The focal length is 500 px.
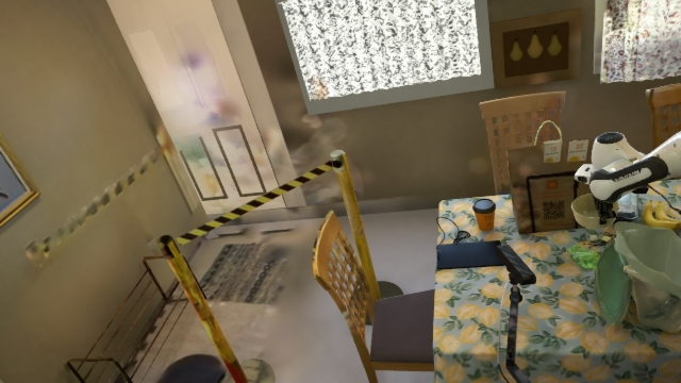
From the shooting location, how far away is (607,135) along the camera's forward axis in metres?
1.459

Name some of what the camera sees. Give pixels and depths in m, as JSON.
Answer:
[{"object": "compost bin", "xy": [663, 315], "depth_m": 1.502}, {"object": "container", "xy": [659, 248], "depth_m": 1.615}, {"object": "crinkled green sheet", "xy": [590, 263], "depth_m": 1.833}, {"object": "chair", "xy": [412, 319], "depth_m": 2.208}]

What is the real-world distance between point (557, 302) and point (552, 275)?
0.451ft

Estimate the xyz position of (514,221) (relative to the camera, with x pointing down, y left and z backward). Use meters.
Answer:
(0.130, -0.744, -2.133)

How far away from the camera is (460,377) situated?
1685 millimetres

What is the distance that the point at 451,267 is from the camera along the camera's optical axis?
6.502ft

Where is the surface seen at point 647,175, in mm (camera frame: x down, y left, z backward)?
(-41, -771, -1253)

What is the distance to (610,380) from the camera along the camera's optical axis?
1.576 meters

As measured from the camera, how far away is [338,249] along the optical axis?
2157mm

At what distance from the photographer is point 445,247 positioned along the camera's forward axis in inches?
82.32

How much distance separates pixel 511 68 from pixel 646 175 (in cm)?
184.4

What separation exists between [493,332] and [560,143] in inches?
29.77

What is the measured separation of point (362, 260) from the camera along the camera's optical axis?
2.768 m

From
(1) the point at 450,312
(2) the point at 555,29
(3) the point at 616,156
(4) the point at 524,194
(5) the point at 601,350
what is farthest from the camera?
(2) the point at 555,29

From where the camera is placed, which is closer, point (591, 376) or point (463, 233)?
point (591, 376)

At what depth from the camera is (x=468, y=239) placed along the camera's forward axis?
2.106 meters

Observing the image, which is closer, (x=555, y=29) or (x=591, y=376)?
(x=591, y=376)

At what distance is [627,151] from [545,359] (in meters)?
0.687
